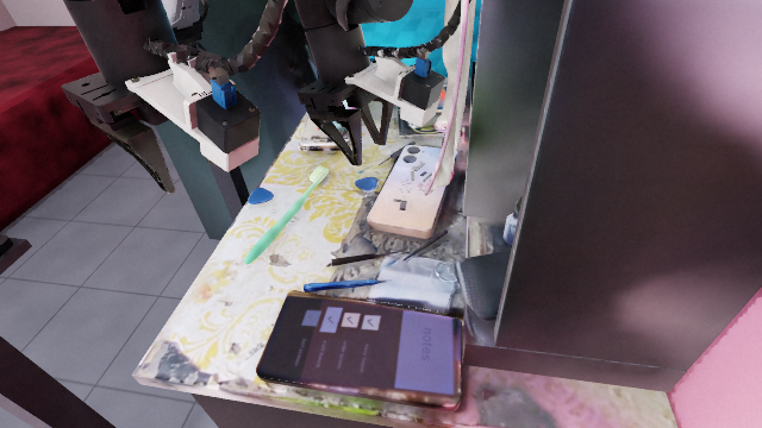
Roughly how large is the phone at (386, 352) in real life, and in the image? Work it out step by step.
Actual span ≈ 16.5 cm
Edge pixels: (270, 334), (461, 365)
Span in the image = √((461 − 270)² + (365 − 334)²) = 193 px
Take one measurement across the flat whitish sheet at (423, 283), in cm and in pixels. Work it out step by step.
Actual span ≈ 7.7 cm
Edge pixels: (376, 275), (453, 288)
Span in the image = √((453 − 376)² + (288 − 275)²) = 78 px
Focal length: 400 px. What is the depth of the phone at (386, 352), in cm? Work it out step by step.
Distance = focal length × actual span ÷ span in the image = 400 × 16.5 ÷ 193 = 34.2 cm
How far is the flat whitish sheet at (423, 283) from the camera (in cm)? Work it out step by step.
Distance = focal length × actual span ÷ span in the image = 400 × 7.7 ÷ 78 = 39.5 cm
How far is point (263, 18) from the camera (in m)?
0.218
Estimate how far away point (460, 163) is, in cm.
54.5
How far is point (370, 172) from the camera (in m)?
0.541
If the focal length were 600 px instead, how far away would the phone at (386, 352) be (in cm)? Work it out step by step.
Distance = focal length × actual span ÷ span in the image = 600 × 16.5 ÷ 193 = 51.3 cm
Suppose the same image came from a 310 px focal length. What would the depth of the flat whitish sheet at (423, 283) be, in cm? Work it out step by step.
Distance = focal length × actual span ÷ span in the image = 310 × 7.7 ÷ 78 = 30.6 cm
